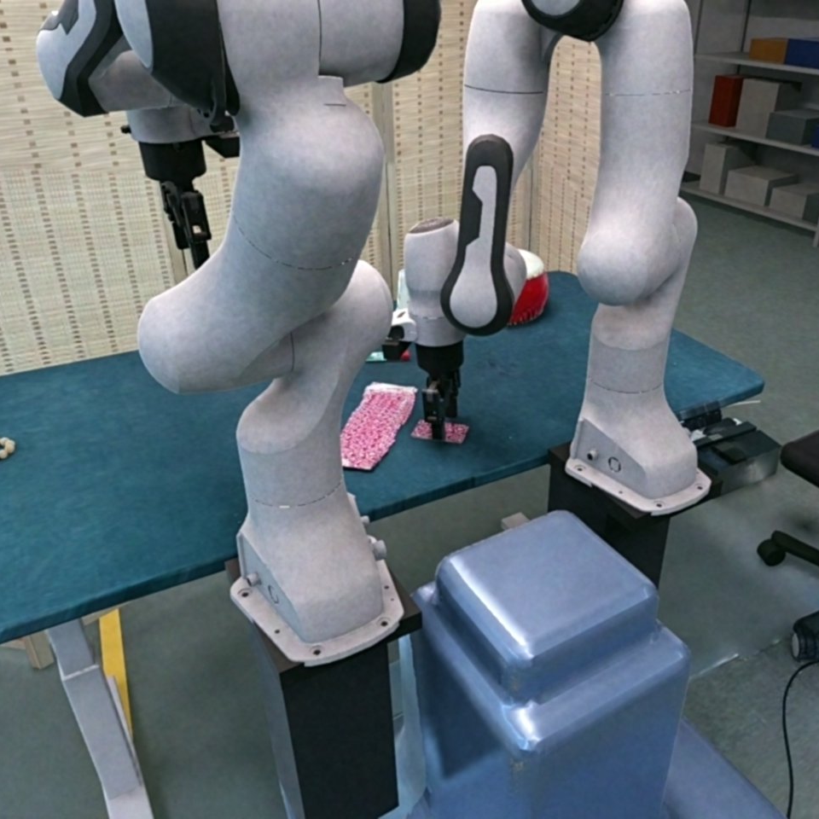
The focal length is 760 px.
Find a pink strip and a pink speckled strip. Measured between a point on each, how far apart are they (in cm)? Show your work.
Pink strip: pixel (352, 428), depth ≈ 126.8 cm
Pink speckled strip: pixel (374, 413), depth ≈ 131.2 cm
Difference across the image ≈ 3.9 cm
Depth difference = 131.2 - 126.8 = 4.4 cm
Straight-line distance = √(difference across the image² + depth difference²) = √(3.9² + 4.4²) = 5.9 cm
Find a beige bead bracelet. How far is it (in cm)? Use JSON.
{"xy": [1, 454], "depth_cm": 117.1}
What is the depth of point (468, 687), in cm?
89.5
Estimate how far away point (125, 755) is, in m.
1.428
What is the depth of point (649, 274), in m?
0.917
